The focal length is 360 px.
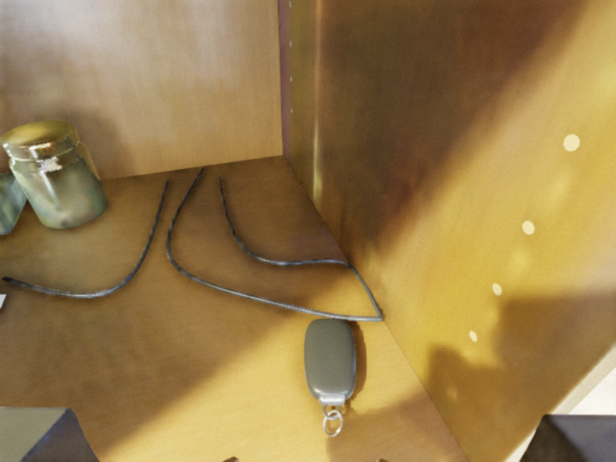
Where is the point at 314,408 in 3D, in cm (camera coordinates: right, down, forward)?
(0.4, 10.3, 21.0)

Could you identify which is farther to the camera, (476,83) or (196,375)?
(196,375)

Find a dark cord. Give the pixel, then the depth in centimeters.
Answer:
(99, 293), 27.0 centimeters

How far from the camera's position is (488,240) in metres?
0.147

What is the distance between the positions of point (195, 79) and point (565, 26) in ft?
1.119

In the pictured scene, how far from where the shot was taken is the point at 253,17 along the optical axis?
1.158 ft

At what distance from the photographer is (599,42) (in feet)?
0.311

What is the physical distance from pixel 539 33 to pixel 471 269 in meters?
0.092

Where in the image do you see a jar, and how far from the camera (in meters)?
(38,165), 0.294 meters

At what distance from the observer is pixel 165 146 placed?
0.401m

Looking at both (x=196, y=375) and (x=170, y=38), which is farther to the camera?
(x=170, y=38)

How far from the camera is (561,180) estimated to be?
0.112 m

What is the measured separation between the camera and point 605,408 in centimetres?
131.0

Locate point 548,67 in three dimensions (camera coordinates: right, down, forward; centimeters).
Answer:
(7.3, -4.9, 10.9)

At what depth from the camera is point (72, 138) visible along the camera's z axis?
12.08 inches

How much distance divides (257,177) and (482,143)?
0.982 ft

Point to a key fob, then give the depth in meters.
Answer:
(321, 354), 0.222 meters

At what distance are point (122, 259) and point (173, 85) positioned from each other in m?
0.184

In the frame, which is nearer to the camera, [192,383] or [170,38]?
[192,383]

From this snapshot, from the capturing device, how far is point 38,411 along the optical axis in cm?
4.6
